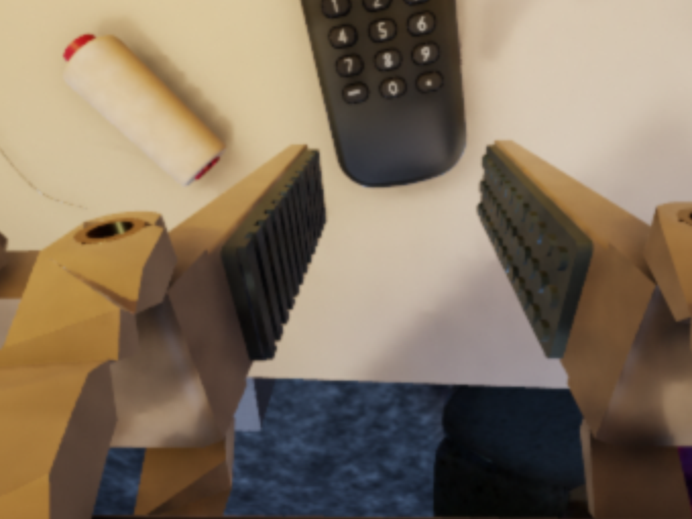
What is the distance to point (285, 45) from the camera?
0.528 ft

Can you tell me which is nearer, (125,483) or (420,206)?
(420,206)

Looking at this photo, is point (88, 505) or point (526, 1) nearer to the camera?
point (88, 505)

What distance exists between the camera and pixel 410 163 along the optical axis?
0.155 m

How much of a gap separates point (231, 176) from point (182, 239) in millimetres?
146

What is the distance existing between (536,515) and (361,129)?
0.891 meters

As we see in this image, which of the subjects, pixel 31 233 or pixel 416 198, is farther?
pixel 31 233

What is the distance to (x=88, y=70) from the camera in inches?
5.88

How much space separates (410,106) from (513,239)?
97mm

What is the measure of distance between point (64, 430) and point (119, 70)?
16.6 cm

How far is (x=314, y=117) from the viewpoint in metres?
0.172

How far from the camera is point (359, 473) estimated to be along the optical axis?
150.6 cm

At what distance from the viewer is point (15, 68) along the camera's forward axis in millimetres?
177

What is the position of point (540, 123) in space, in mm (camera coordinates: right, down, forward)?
(88, -60, 163)

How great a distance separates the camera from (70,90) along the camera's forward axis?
179mm

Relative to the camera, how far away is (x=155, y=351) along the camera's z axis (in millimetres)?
41

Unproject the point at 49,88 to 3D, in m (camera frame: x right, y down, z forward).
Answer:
(-0.119, -0.070, 0.179)
